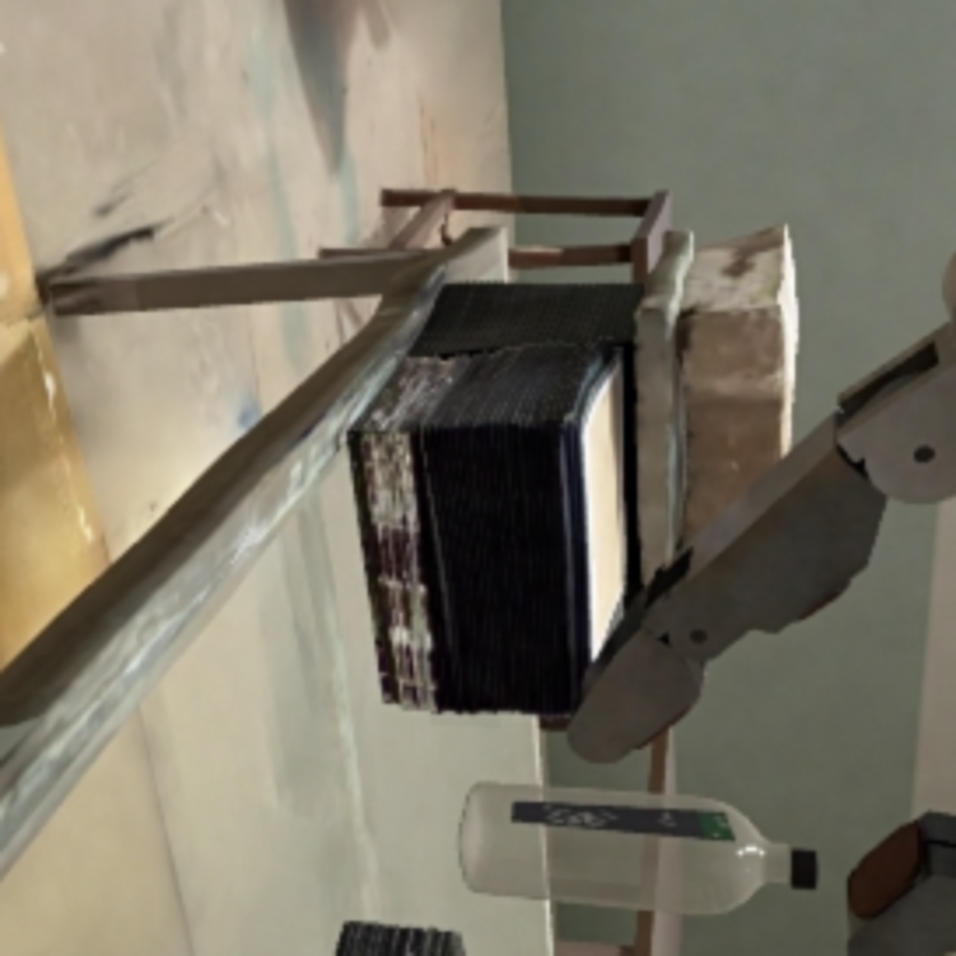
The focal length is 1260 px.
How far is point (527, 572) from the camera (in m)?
0.648
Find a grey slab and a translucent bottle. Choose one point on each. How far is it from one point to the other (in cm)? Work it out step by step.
Grey slab: at (653, 379), depth ≈ 67.8 cm
Translucent bottle: at (709, 849), depth ≈ 85.6 cm
Difference in the image plane ≈ 29.8 cm
Depth difference = 85.6 - 67.8 = 17.8 cm
Distance = √(difference in the image plane² + depth difference²) = √(29.8² + 17.8²) = 34.7 cm
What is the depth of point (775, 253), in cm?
70.9
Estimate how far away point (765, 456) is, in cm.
70.8
